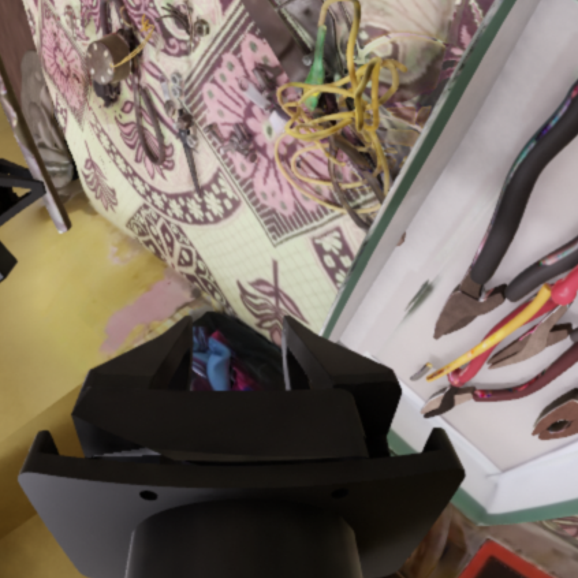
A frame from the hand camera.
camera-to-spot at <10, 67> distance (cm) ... 89
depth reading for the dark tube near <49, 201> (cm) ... 39
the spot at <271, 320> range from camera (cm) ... 51
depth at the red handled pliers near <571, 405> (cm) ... 23
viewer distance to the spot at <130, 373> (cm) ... 10
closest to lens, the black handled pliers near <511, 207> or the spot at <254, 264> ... black handled pliers near <511, 207>
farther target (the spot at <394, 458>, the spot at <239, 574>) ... spot at <394, 458>
